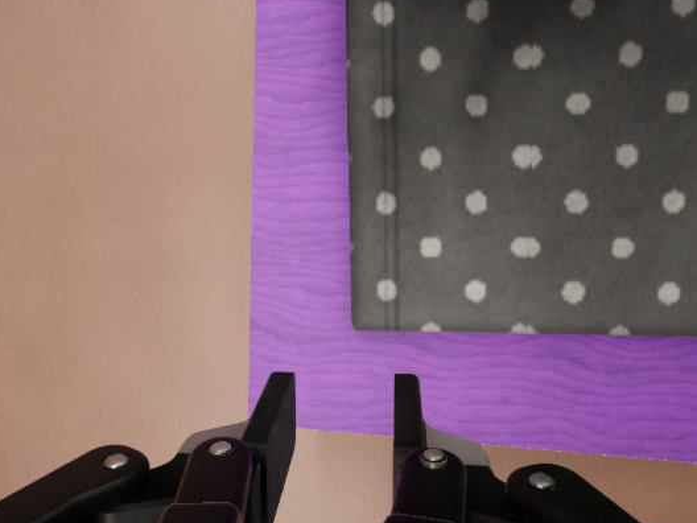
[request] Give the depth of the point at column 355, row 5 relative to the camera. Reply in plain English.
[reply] Estimated at 24.1 centimetres.
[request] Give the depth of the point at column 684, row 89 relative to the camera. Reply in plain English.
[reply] Estimated at 23.7 centimetres.
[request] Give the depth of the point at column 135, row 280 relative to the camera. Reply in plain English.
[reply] Estimated at 38.4 centimetres.
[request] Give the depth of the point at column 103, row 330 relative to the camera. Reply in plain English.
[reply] Estimated at 39.2 centimetres.
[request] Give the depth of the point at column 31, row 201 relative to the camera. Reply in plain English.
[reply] Estimated at 38.0 centimetres.
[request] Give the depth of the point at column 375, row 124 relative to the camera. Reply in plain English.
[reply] Estimated at 24.9 centimetres.
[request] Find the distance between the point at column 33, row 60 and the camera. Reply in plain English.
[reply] Approximately 36.3 centimetres.
